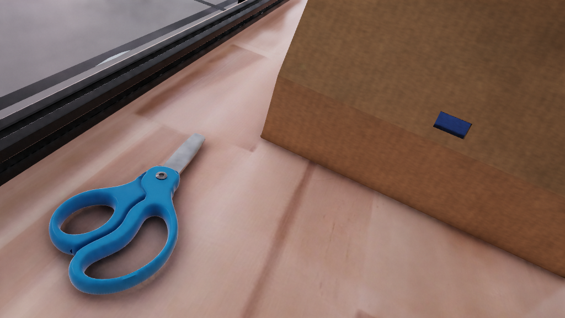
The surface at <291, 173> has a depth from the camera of 9 inches.
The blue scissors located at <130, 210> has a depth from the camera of 7 inches.
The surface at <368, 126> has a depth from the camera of 9 inches.
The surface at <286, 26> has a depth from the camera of 19 inches.
